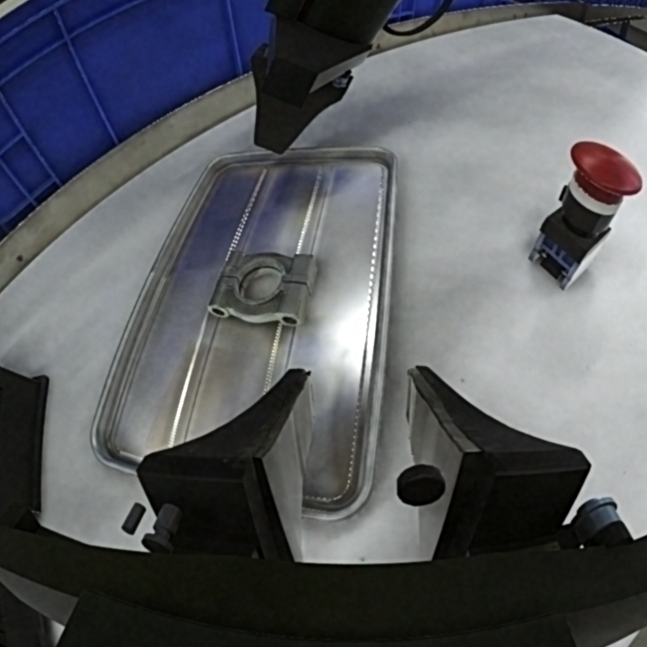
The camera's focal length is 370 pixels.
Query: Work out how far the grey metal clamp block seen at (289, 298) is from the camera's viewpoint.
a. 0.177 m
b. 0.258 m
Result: a.
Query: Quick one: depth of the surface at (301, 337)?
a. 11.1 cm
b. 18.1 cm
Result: b.
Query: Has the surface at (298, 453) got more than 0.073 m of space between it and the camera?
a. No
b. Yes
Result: b.
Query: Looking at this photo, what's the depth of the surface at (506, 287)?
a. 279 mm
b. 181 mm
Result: b.
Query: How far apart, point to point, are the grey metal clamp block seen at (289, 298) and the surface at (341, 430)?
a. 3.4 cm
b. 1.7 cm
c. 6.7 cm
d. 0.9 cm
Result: c.
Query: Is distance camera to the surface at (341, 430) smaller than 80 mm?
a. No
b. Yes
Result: a.
